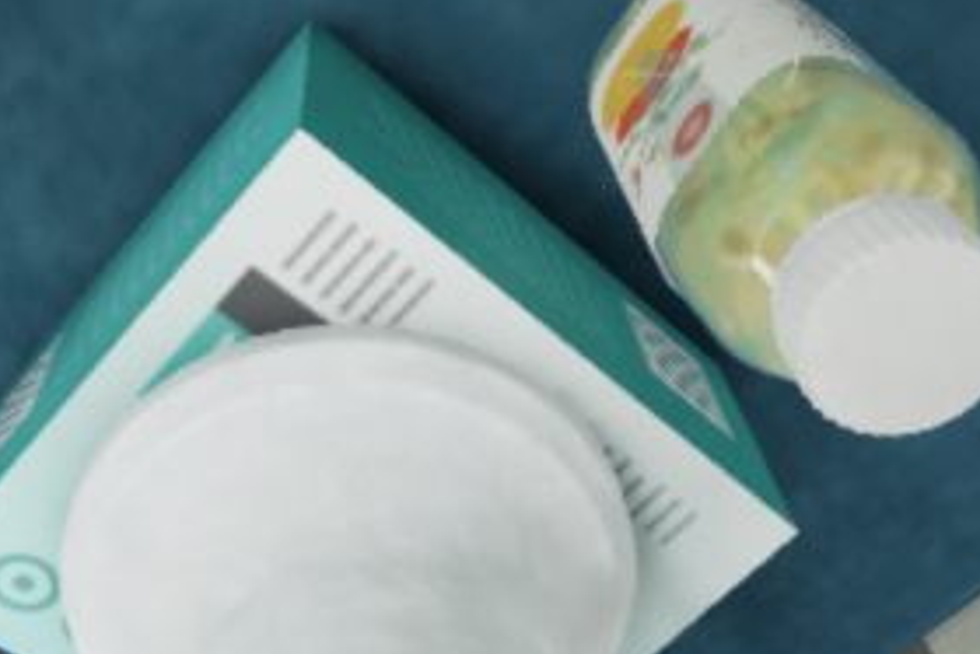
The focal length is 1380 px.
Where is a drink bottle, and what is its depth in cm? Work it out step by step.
Position in the image: (813, 131)
Edges: (652, 251), (874, 61)
Apparent span = √((874 - 652)² + (251 - 61)²) = 292 px
True span ≈ 5.9 cm
Depth = focal length × true span / apparent span = 1380 × 5.9 / 292 = 27.9 cm
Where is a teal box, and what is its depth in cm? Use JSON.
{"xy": [299, 166], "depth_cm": 30.1}
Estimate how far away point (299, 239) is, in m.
0.310
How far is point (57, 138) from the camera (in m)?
0.389
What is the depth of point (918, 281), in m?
0.237
